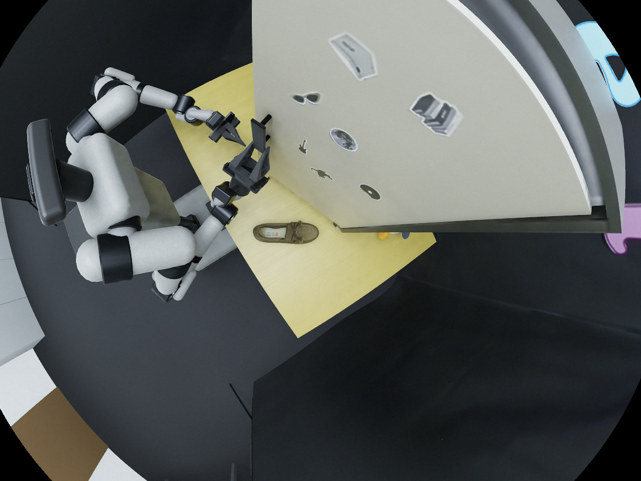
### depth of the point at x=350, y=14
Answer in cm. Leave out the unit.
13.2

### Less than 8.4 cm between the lens and the point at x=566, y=220? Return a boolean.
False

### Camera-to-brown shoe located at x=298, y=236 range? Answer in cm. Leave out the unit.
91.5

### Estimate the camera's range to the point at x=368, y=89. Answer in cm. Leave out the unit.
20.9

### How far apart, point to point, are the point at x=368, y=89 and the brown shoe located at x=298, y=236? Answer in cm. Leave out the unit.
73.0

### Can you tell if the point at x=399, y=178 is more than 13 cm away from the camera? Return a boolean.
True

### What's the straight distance from the point at x=69, y=130 over to the point at x=221, y=198? Answer in cm. Leave out the unit.
39.2

### whats closer to the camera the point at x=378, y=68 or the point at x=221, y=198
point at x=378, y=68

